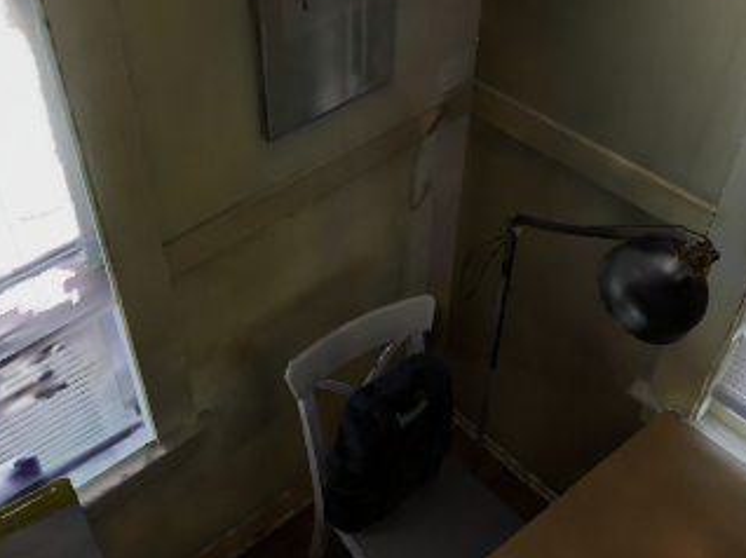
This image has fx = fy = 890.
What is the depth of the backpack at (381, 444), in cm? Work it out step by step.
True size ~ 39.8 cm
Edges: (326, 490), (454, 385)
Apparent size = sqrt((454 - 326)**2 + (490 - 385)**2) = 166 px
Depth = focal length * true size / apparent size = 890 * 39.8 / 166 = 213.4 cm
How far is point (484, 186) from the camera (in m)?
2.290
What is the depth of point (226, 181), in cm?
180.1
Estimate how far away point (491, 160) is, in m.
2.220
